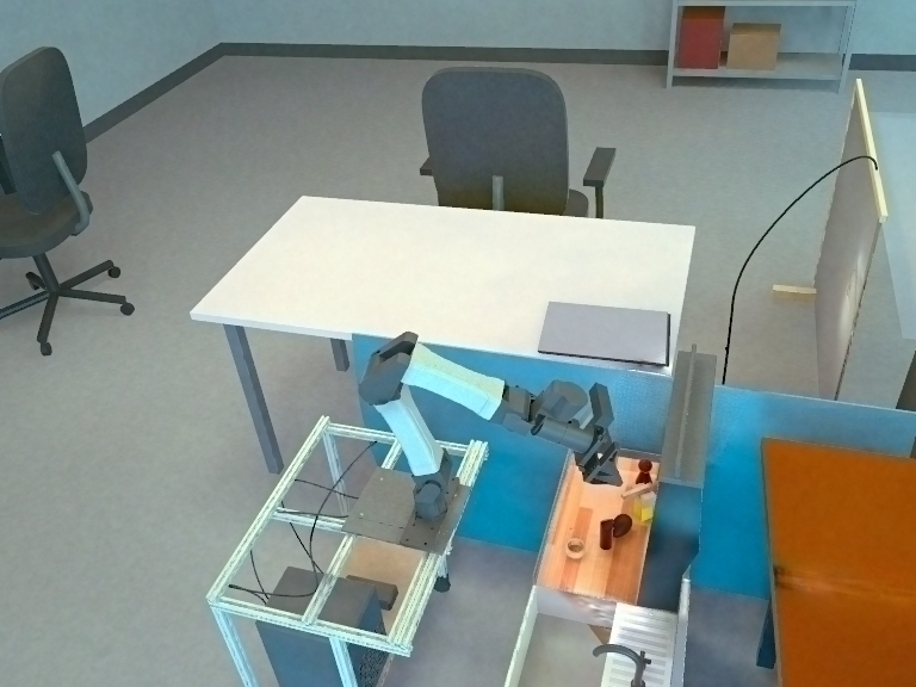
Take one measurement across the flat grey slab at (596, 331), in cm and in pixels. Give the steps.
Real size: about 30.8 cm
Edges: (542, 326), (670, 339)
Apparent size = sqrt((670 - 542)^2 + (339 - 326)^2) = 129 px
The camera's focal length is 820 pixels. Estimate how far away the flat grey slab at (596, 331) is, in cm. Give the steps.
Distance from the camera = focal length * real size / apparent size = 820 * 30.8 / 129 = 195.8 cm
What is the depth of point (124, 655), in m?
2.20
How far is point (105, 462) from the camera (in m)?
2.82
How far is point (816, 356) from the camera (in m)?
2.97
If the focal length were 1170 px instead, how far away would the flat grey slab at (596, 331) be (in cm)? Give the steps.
Distance from the camera = focal length * real size / apparent size = 1170 * 30.8 / 129 = 279.3 cm
